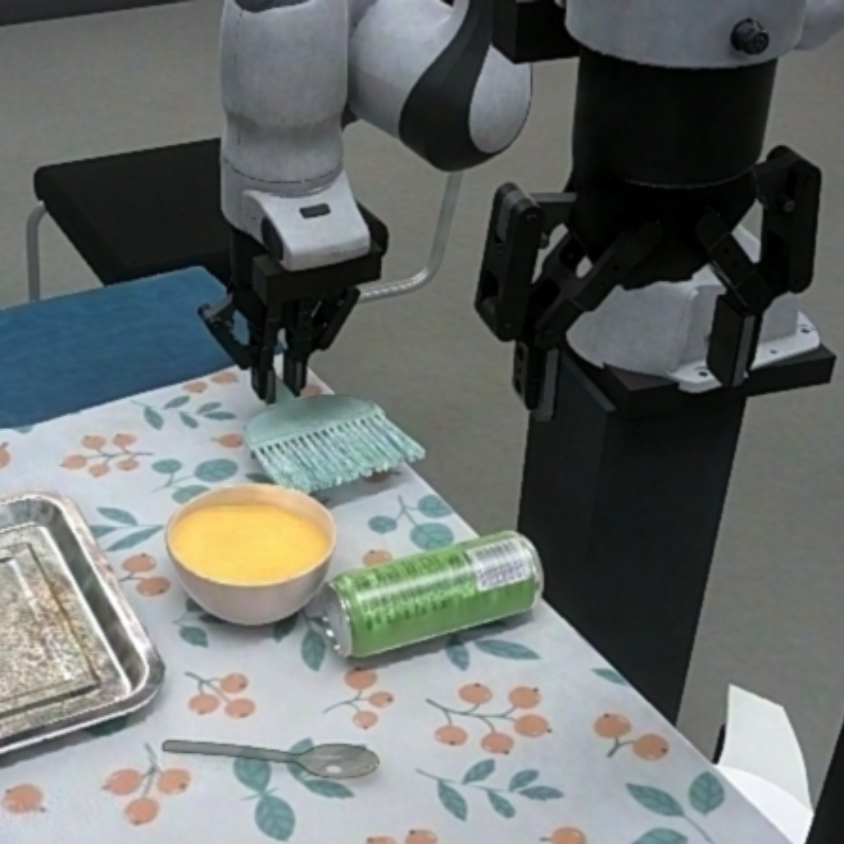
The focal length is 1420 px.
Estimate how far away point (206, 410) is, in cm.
120.2
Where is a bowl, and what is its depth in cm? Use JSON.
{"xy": [218, 559], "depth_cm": 96.9}
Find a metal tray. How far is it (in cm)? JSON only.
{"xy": [0, 676], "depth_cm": 93.2}
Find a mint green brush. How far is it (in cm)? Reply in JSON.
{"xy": [367, 444], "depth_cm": 110.6}
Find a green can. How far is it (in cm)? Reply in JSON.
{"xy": [371, 622], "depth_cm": 92.2}
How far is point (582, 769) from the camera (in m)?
0.878
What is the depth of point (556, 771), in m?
0.877
